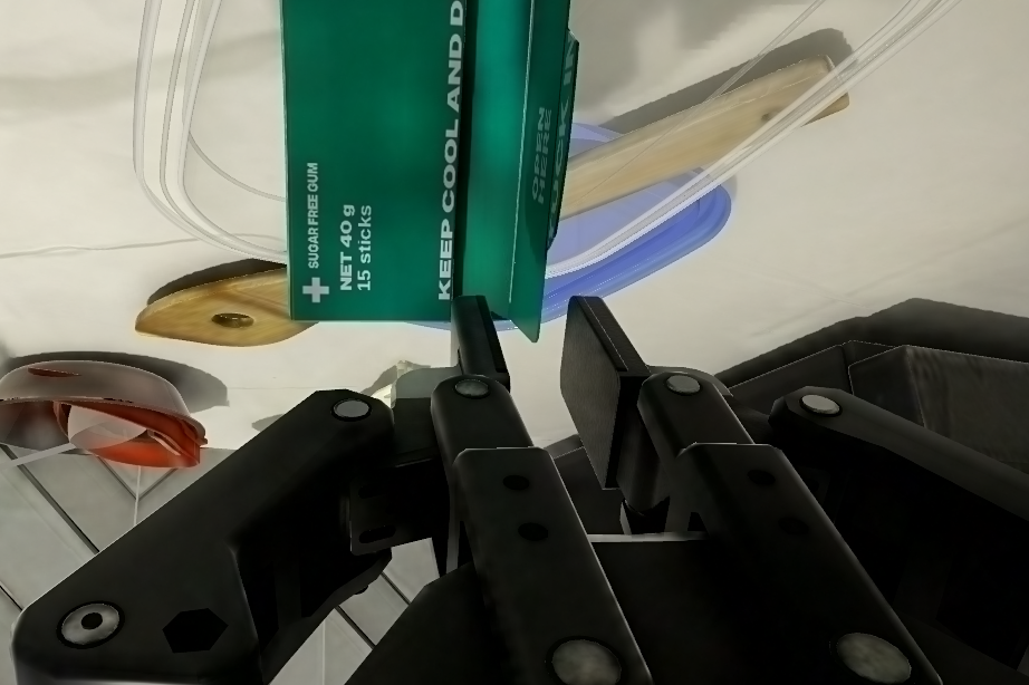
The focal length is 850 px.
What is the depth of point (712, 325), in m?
0.442
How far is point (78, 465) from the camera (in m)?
0.627
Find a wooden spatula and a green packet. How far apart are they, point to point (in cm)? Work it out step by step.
Wooden spatula: pixel (273, 320), depth ≈ 38.1 cm
Green packet: pixel (415, 206), depth ≈ 19.9 cm
Gap across the image ≈ 6.6 cm
Depth gap = 38.1 − 19.9 = 18.2 cm
Distance = √(gap across the image² + depth gap²) = √(6.6² + 18.2²) = 19.4 cm
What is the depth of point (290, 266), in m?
0.198
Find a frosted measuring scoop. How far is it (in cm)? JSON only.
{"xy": [103, 432], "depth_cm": 52.6}
